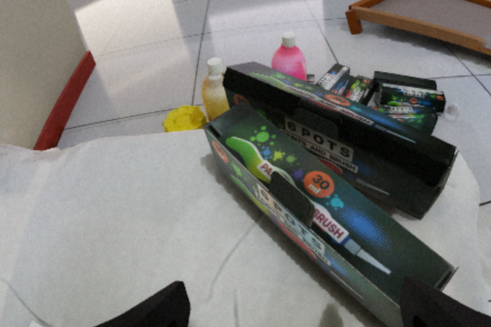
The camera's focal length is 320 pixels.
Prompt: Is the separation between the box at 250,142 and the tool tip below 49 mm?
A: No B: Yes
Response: A

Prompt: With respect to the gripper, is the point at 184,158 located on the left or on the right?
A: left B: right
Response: A

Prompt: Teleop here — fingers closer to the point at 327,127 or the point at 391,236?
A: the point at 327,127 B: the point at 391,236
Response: B

